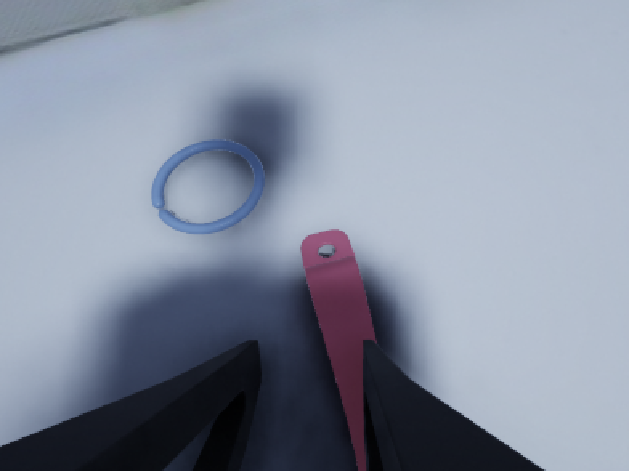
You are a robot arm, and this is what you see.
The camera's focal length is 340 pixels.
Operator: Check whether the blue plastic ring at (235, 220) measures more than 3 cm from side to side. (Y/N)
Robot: Y.
